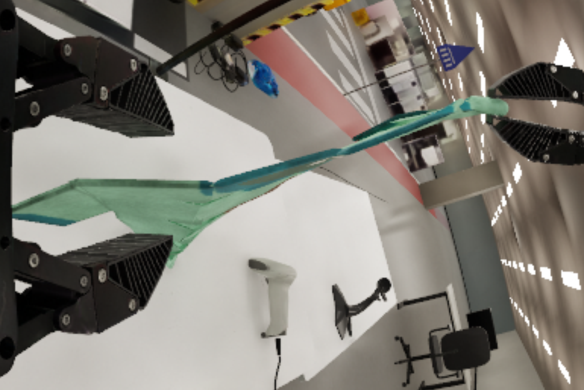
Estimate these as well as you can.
Q: Is point column 505, row 90 less than 50 centimeters from the gripper's fingertips? Write 1 for yes and 0 for no.
A: 1
Q: Shift the hand to face point column 113, row 349: how much over and up or down?
A: 17.8 centimeters left / 20.0 centimeters down
Q: Figure out the distance from the fingertips to point column 169, row 345.
A: 39.1 centimeters
Q: From the tips of the fingers, how far forward along the approach axis is point column 113, row 349?
A: 20.0 centimeters
